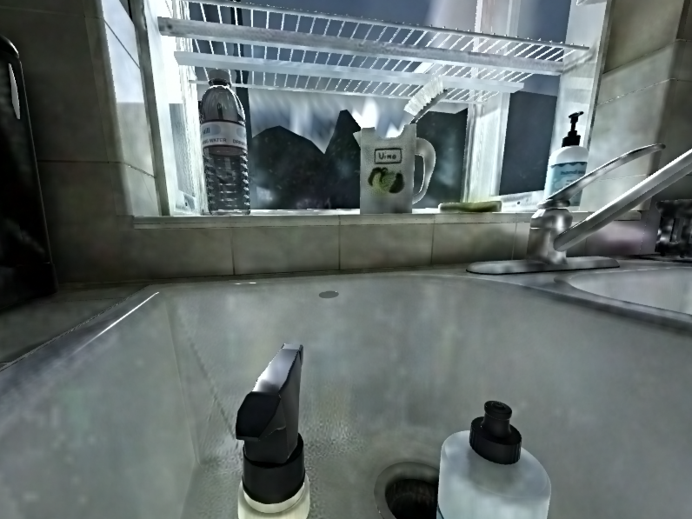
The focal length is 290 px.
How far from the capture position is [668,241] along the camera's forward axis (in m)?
0.593

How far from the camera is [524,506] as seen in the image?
0.510 ft

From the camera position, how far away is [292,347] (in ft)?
0.604

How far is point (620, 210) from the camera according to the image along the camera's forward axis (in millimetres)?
390

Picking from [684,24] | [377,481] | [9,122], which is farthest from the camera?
[684,24]

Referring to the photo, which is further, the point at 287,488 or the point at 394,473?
the point at 394,473

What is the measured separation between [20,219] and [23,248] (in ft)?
0.095

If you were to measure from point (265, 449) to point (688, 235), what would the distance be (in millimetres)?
761

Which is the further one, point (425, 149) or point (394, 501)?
point (425, 149)

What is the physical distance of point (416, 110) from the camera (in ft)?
2.109

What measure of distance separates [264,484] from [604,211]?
0.472 meters

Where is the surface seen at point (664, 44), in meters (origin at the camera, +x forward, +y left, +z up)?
(0.609, -0.533, 0.359)

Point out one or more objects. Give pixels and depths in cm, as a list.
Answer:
- white jug [379, 159]: 64.9 cm
- clear water bottle [231, 161]: 40.9 cm
- faucet spout [577, 233]: 43.2 cm

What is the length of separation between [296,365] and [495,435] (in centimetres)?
12.6

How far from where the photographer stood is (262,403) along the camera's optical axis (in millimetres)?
116

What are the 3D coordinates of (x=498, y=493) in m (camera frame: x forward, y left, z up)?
(0.159, -0.082, -0.131)

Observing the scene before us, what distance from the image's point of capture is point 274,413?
0.111m

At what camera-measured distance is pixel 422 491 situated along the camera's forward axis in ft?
1.229
